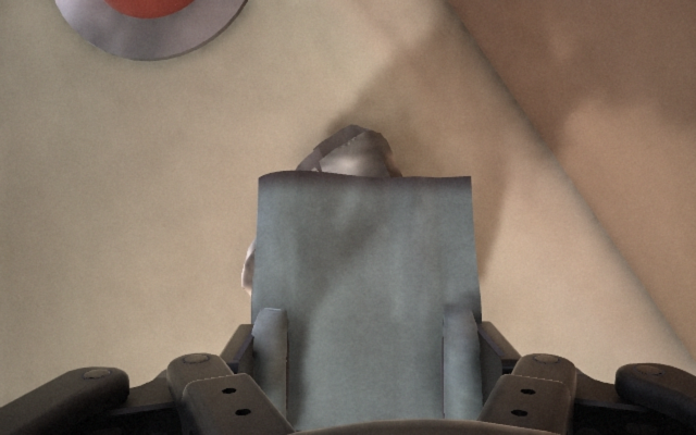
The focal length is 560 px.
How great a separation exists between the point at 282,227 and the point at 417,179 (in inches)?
1.60

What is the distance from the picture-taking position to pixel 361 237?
16.0 cm

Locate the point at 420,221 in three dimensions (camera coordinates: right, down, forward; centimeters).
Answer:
(2.1, 0.1, 16.0)

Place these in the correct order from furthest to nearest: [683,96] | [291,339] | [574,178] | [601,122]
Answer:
[574,178] > [601,122] > [683,96] > [291,339]

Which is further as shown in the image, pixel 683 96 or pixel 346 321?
pixel 683 96

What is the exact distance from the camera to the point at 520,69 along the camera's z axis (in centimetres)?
26.5

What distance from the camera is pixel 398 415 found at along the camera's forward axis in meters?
0.157

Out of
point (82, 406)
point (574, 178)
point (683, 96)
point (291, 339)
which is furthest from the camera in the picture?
point (574, 178)

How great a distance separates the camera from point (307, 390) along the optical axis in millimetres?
154

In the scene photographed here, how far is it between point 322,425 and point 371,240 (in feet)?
0.172

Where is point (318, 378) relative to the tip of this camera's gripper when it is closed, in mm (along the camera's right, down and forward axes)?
(-13, 5, -13)

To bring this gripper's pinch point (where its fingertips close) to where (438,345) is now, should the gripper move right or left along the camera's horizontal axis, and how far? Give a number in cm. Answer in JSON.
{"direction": "right", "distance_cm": 2.0}

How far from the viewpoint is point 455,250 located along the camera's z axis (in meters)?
0.159

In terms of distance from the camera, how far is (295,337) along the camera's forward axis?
0.155 meters

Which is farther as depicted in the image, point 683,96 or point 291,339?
point 683,96

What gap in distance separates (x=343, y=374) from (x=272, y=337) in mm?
25

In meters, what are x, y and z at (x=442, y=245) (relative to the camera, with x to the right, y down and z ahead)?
(0.027, 0.008, 0.160)

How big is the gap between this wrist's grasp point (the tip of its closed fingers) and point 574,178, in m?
0.158

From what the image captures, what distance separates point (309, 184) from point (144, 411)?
2.87 inches

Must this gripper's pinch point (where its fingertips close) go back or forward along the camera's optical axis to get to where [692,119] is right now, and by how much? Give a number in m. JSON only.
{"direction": "forward", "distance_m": 0.026}

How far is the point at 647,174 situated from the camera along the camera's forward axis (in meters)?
0.227

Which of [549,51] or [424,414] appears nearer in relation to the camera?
[424,414]

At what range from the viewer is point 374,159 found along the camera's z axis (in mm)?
227

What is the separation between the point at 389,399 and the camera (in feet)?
0.516

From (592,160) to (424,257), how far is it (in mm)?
134

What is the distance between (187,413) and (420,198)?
9.1 centimetres

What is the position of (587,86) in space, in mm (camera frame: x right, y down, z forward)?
(99, -54, 231)
